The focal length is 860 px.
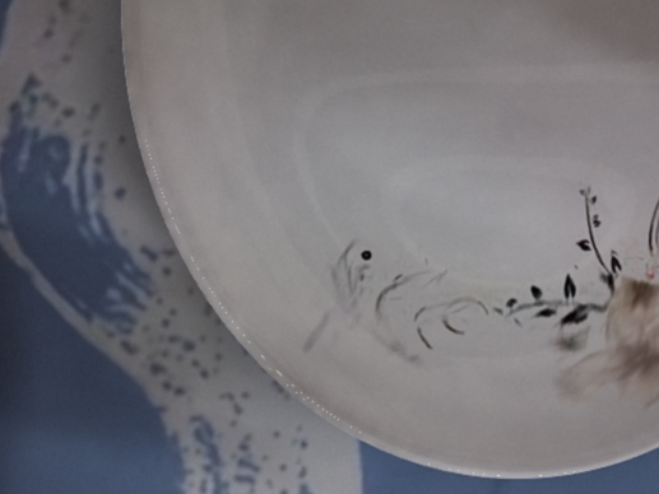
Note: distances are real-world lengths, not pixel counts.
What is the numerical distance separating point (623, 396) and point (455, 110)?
2.87 inches

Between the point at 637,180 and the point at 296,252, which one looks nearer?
the point at 296,252

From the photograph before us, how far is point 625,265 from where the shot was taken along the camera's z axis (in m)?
0.199

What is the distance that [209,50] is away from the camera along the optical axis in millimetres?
154

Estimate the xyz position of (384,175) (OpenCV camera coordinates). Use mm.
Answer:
(11, -15, 179)

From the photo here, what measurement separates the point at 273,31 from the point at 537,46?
60 millimetres

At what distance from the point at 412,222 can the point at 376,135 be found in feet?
0.066

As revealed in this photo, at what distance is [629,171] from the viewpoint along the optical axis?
19.9 centimetres

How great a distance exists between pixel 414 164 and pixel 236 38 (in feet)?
0.152

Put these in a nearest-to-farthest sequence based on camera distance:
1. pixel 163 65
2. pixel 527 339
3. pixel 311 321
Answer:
pixel 163 65 < pixel 311 321 < pixel 527 339

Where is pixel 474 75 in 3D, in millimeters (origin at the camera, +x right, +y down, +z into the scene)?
(31, -37, 182)

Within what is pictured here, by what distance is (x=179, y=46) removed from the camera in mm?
146

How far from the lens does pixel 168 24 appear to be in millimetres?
143

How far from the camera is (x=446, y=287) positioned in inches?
7.30

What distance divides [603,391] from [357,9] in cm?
9.8

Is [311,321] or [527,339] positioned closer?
[311,321]

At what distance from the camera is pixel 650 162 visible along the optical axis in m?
0.200

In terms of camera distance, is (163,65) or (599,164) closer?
(163,65)

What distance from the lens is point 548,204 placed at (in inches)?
7.60

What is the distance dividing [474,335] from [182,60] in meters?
0.085

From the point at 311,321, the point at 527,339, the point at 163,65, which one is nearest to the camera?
the point at 163,65

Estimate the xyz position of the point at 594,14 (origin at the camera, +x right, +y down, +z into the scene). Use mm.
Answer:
(59, -52, 190)

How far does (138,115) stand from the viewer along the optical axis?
13.6 cm
